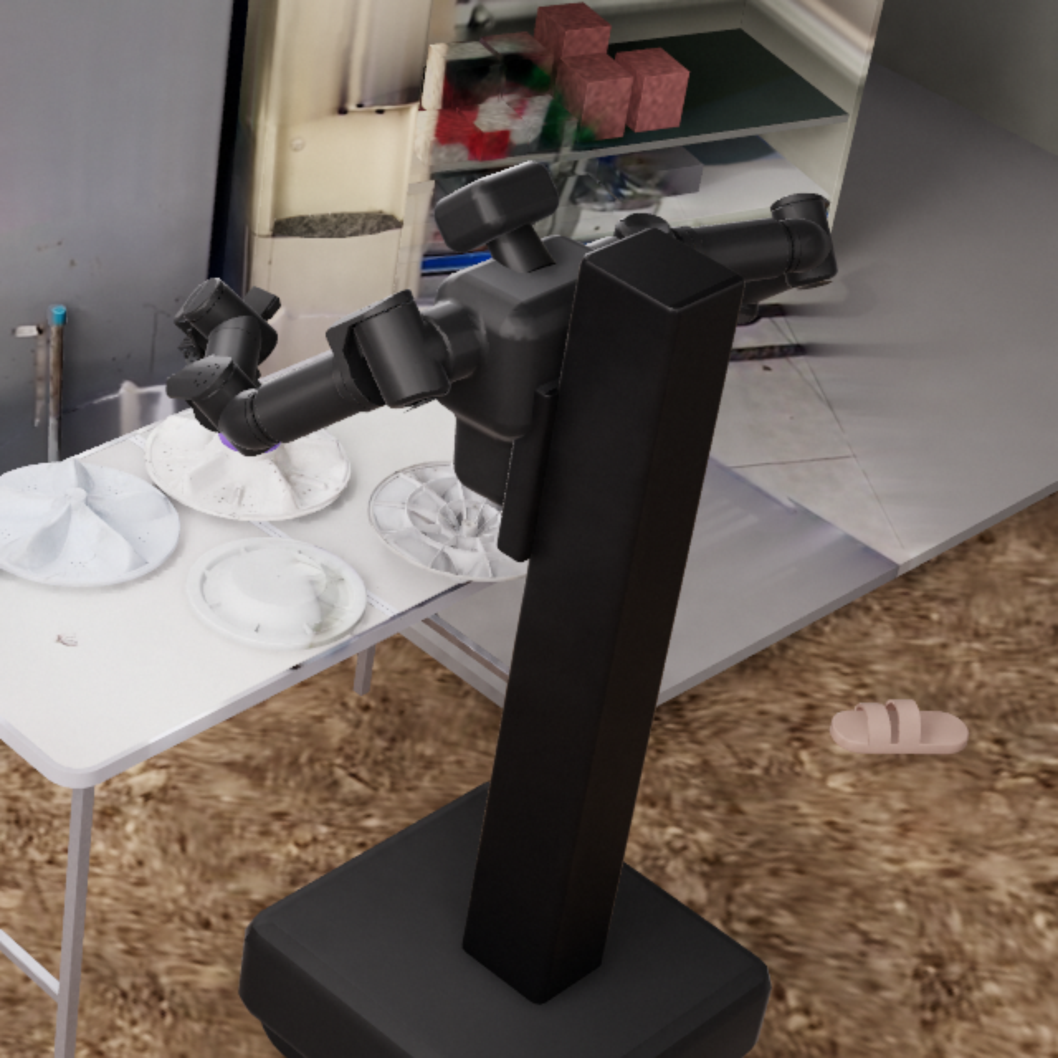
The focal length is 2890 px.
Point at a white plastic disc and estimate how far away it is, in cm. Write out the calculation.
Pixel: (291, 582)
Edge pixels: (185, 594), (366, 594)
Size in the image = 366 - 185 = 181 px
Real size ≈ 26.3 cm
Depth = focal length · real size / size in the image = 2890 · 26.3 / 181 = 419.9 cm
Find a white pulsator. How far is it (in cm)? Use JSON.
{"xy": [116, 541], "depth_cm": 416.0}
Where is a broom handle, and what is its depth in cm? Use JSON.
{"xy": [55, 318], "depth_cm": 489.4}
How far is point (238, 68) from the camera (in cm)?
522.6
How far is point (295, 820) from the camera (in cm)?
484.3
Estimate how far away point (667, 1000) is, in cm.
423.8
